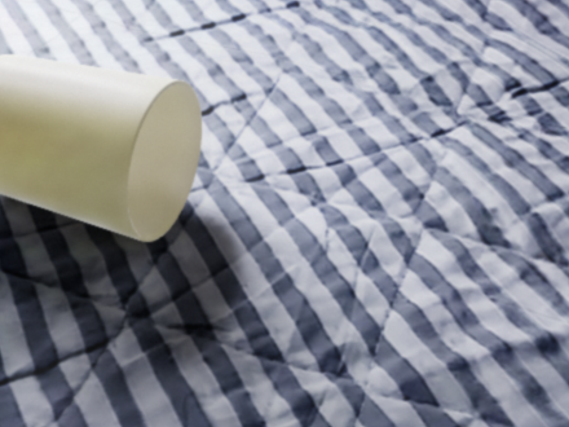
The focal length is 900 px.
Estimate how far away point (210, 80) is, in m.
0.519
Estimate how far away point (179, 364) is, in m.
0.361
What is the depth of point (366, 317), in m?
0.379
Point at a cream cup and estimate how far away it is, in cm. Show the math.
Pixel: (14, 133)
Edges: (62, 214), (92, 65)
Span in the image = √((92 − 62)² + (214 − 65)²) = 152 px
Physical span ≈ 6.8 cm
Distance from the camera = focal length × physical span ÷ span in the image = 900 × 6.8 ÷ 152 = 40.3 cm
